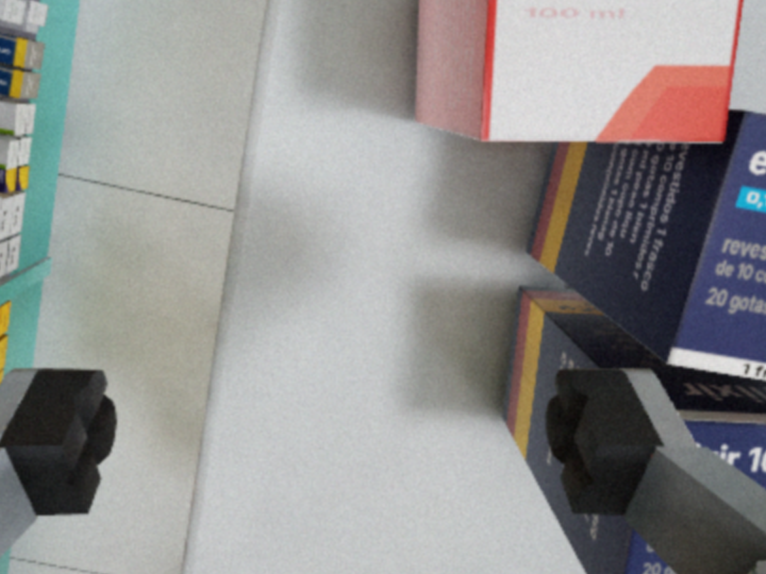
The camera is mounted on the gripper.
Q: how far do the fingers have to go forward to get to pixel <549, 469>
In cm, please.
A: 6.6 cm
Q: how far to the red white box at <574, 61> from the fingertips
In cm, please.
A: 9.6 cm
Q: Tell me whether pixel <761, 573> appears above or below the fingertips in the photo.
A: below
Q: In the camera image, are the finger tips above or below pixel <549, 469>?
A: above
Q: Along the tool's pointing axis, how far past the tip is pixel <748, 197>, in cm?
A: 5.5 cm
